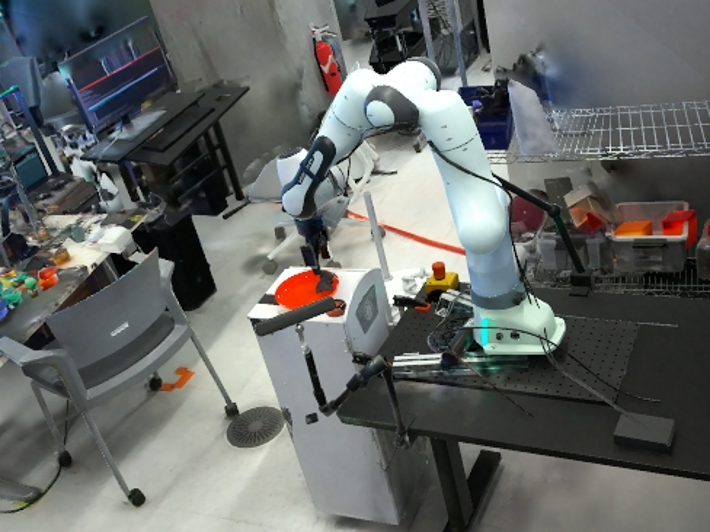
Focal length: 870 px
how far between the surface at (298, 226) and the yellow emergency stop box located at (441, 278)
Answer in a sentence.
The estimated distance from the yellow emergency stop box located at (441, 278) to the surface at (298, 226) is 43 cm.
The surface at (358, 287) closer than 100 cm to the lens?
no
please estimate depth for the surface at (489, 483)
Answer in a sentence.
Seen from the camera, the surface at (489, 483) lies at a depth of 275 cm.
Between the surface at (463, 242) and the surface at (626, 320), how far is it? Answer in a sentence.
Between the surface at (626, 320) and the surface at (463, 242), the distance is 57 cm.
Is it the surface at (463, 242) or the surface at (298, 226) that's farther from the camera? Answer in a sentence.
Looking at the surface at (463, 242) and the surface at (298, 226), the one further back is the surface at (298, 226).
depth of the yellow emergency stop box located at (441, 278)
Answer in a sentence.
The distance from the camera to the yellow emergency stop box located at (441, 278) is 242 cm.
distance from camera to the surface at (393, 348)? Answer in a sentence.
From the lens, the surface at (393, 348) is about 229 cm away.
